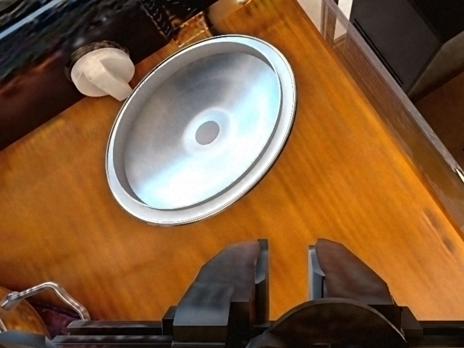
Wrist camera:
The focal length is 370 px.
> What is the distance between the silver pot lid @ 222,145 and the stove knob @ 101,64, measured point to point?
0.064 meters
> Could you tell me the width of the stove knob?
That'd be about 0.028 meters.
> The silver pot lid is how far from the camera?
I'd estimate 0.170 meters.
